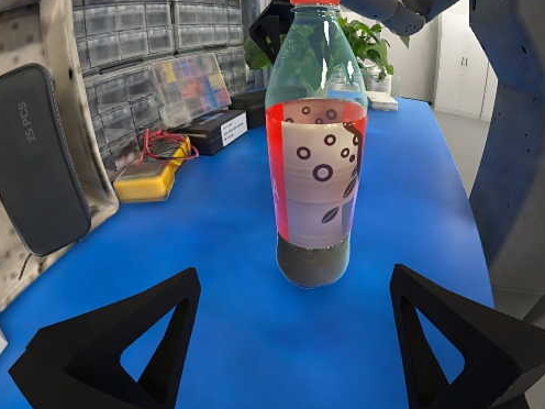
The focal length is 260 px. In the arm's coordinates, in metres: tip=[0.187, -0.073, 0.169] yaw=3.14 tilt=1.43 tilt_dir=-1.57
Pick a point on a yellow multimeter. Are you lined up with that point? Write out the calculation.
Yellow multimeter: at (153, 177)
Where the gripper would land if it went straight down: (295, 359)
Gap right in the image ≈ -0.192 m
Gap up in the image ≈ 0.198 m
Image right, in the arm's axes = (cos(yaw), sin(yaw)) = (cos(3.14), sin(3.14)) = (-1.000, 0.002)
Image up, in the arm's axes = (-sin(yaw), cos(yaw)) = (-0.002, -1.000)
Move = gap right × image right + gap up × image up = -0.192 × (-1.000, 0.002) + 0.198 × (-0.002, -1.000) = (0.192, -0.198) m
New position = tip + move = (0.187, -0.073) + (0.192, -0.198) = (0.379, -0.271) m
Distance to move = √(0.192² + (-0.198)²) = 0.276 m
Lined up (within 0.02 m)? 0.276 ≥ 0.02, so no
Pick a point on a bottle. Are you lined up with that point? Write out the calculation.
Bottle: at (306, 144)
Where the gripper would land if it went straight down: (295, 359)
Gap right in the image ≈ 0.006 m
Gap up in the image ≈ 0.059 m
Image right, in the arm's axes = (cos(yaw), sin(yaw)) = (cos(3.14), sin(3.14)) = (-1.000, 0.002)
Image up, in the arm's axes = (-sin(yaw), cos(yaw)) = (-0.002, -1.000)
Move = gap right × image right + gap up × image up = 0.006 × (-1.000, 0.002) + 0.059 × (-0.002, -1.000) = (-0.006, -0.059) m
New position = tip + move = (0.187, -0.073) + (-0.006, -0.059) = (0.181, -0.132) m
Distance to move = √((-0.006)² + (-0.059)²) = 0.059 m
Lined up (within 0.02 m)? 0.059 ≥ 0.02, so no
